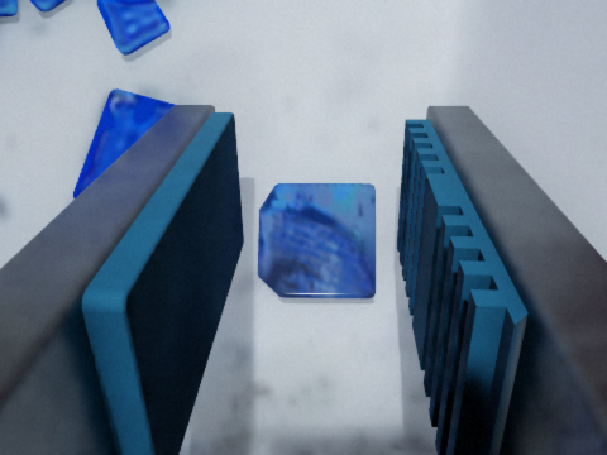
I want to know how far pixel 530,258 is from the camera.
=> 4.0 cm
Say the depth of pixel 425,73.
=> 9.7 cm
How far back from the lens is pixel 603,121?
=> 7.8 cm
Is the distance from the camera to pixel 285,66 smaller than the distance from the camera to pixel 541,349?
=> no
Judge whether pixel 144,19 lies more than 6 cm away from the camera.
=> yes
